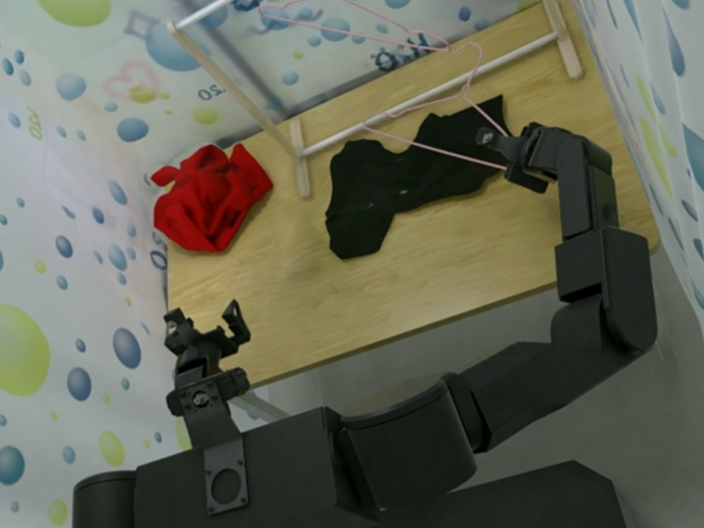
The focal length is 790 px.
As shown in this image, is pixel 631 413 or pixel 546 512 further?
pixel 631 413

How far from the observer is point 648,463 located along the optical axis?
6.106 ft

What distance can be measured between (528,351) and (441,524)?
36.90 inches

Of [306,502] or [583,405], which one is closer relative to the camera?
[306,502]

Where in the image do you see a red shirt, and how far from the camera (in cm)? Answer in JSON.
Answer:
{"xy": [207, 210], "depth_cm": 168.3}

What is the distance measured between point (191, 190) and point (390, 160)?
425 millimetres

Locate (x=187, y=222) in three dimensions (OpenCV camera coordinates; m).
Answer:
(-0.351, -0.087, 1.679)

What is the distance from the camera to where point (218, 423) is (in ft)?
2.893

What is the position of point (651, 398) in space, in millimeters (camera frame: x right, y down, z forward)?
(718, 324, 1922)

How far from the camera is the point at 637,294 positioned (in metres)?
1.047

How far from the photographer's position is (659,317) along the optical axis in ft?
5.508

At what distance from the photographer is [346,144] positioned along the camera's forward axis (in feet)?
5.450

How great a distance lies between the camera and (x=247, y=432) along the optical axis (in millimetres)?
888

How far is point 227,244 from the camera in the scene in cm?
170.0

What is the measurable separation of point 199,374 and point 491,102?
761 mm

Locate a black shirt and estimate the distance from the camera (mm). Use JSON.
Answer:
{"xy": [354, 233], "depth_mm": 1569}

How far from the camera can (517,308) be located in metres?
2.172

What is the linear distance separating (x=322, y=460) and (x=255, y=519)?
0.098m

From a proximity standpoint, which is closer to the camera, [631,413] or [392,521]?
[392,521]
